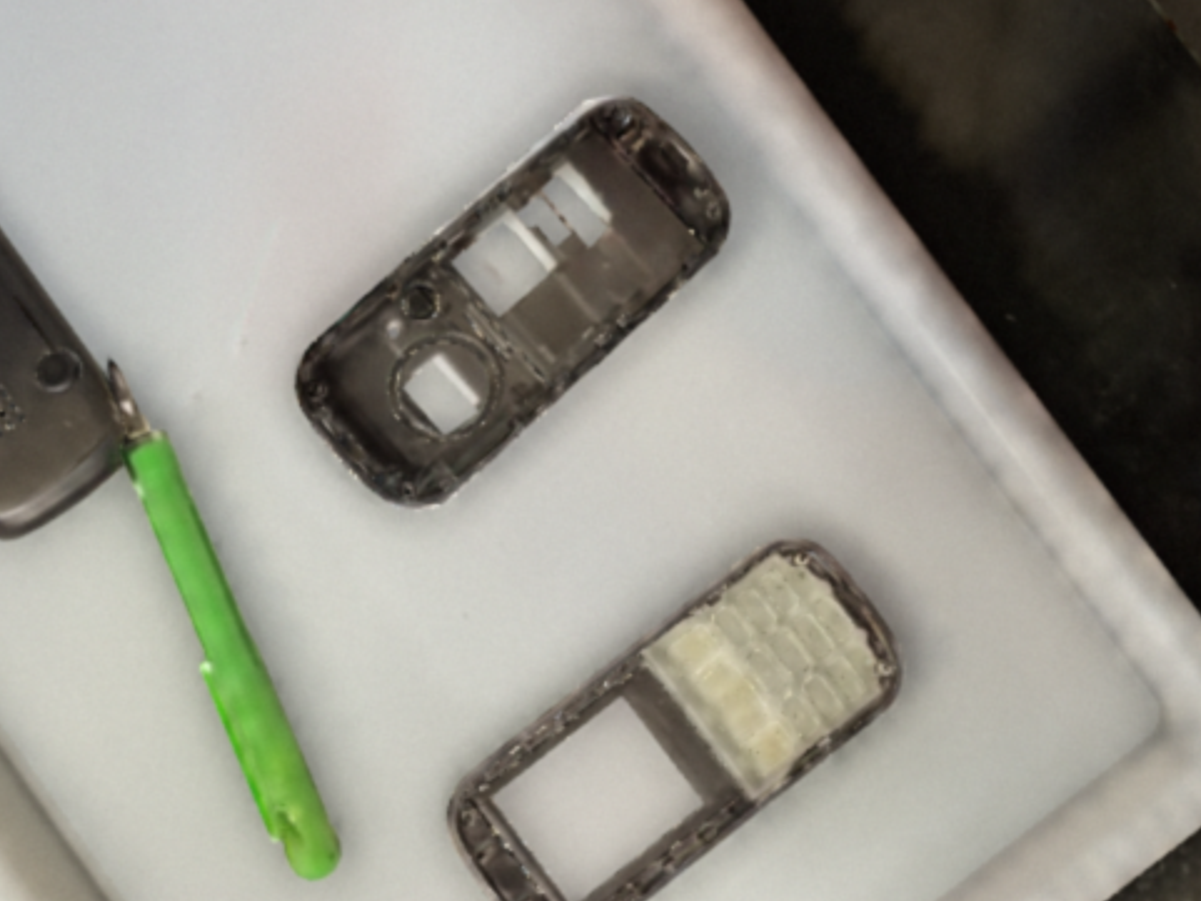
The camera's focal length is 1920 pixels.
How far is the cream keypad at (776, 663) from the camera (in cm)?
42.0
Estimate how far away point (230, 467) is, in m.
0.425
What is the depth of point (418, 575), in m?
0.424
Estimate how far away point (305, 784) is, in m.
0.409
